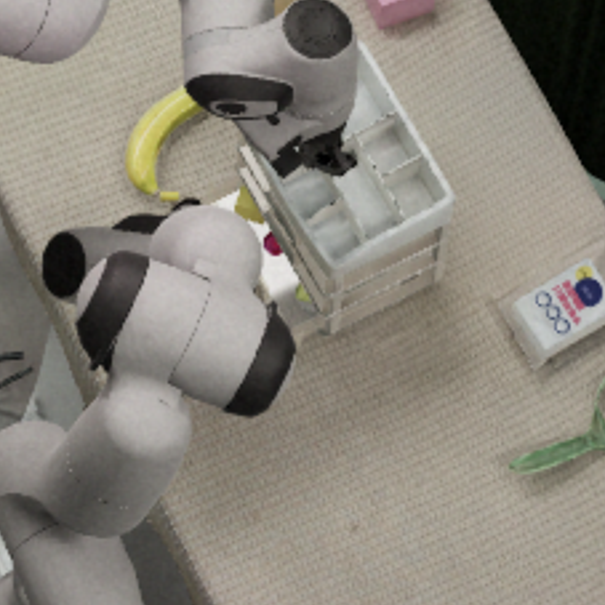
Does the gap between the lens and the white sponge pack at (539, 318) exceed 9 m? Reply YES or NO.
NO

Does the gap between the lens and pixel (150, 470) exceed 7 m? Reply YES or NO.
NO

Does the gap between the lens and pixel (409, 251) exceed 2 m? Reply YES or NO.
YES

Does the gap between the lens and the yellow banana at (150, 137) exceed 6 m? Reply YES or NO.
NO

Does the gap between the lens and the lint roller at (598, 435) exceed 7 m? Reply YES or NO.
NO

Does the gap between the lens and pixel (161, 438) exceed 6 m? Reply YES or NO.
NO

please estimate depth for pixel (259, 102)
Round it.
4.1 m

